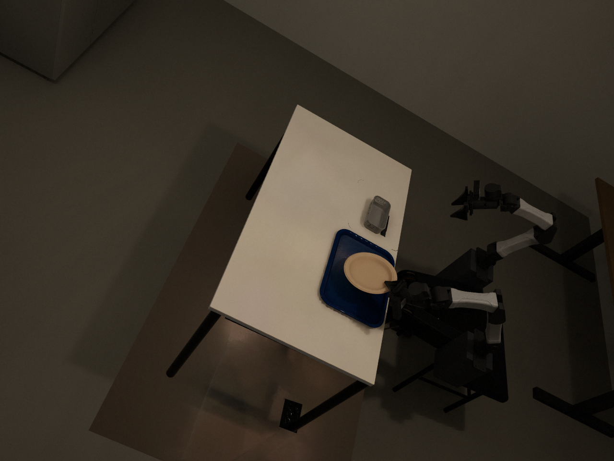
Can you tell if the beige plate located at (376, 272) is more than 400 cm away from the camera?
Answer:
No
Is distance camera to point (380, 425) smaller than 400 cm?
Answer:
Yes
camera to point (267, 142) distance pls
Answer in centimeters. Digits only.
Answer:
367
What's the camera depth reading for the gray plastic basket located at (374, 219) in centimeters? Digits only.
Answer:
262
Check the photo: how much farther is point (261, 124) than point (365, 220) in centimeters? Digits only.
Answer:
118
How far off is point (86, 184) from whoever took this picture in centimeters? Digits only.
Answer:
290
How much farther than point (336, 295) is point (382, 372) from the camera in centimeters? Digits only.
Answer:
82
